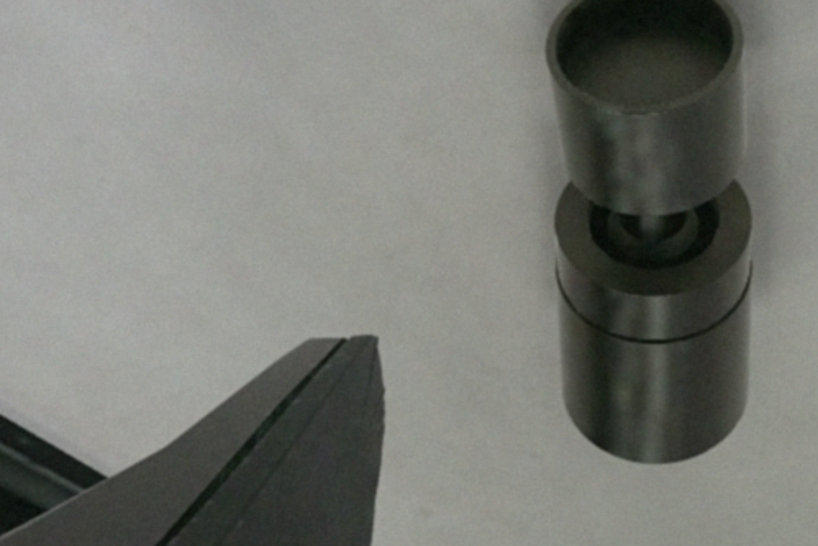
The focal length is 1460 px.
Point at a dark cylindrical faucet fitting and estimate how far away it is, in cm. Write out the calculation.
Location: (607, 63)
Endpoints: (554, 223), (752, 214)
Apparent size = √((752 − 554)² + (223 − 214)²) = 198 px
Actual size ≈ 2.6 cm
Depth = focal length × actual size ÷ apparent size = 1460 × 2.6 ÷ 198 = 19.2 cm
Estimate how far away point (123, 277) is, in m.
0.23
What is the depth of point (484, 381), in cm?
24.8
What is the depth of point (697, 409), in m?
0.21
